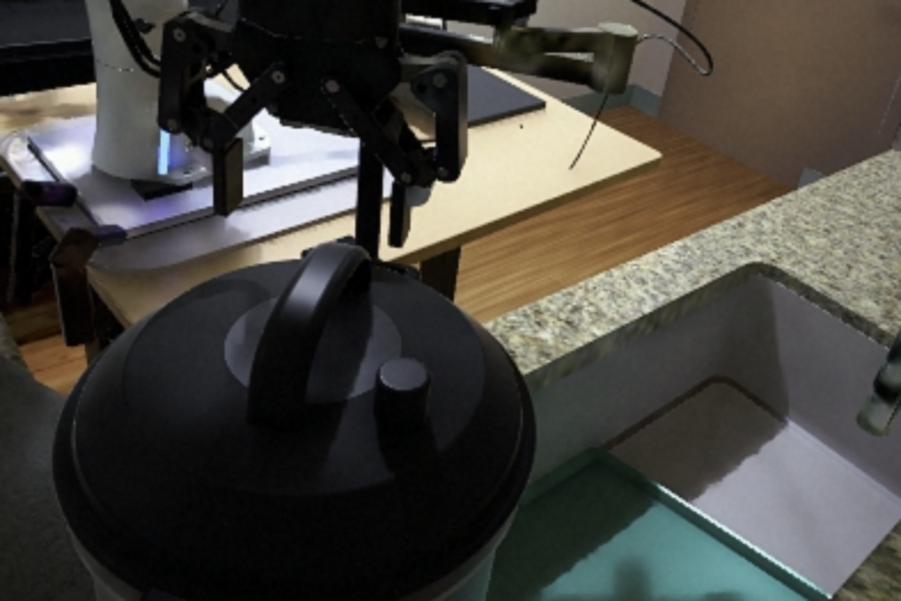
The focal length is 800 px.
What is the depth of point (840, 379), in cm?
109.3
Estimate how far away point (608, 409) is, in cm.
104.1
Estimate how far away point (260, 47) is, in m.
0.374
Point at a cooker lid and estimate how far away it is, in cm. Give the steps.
Location: (411, 430)
Opposite edges: (55, 434), (536, 434)
Span in pixels = 536 - 55 = 481 px
Actual span ~ 26.9 cm
Distance from the camera = focal length * actual span / span in pixels = 800 * 26.9 / 481 = 44.7 cm
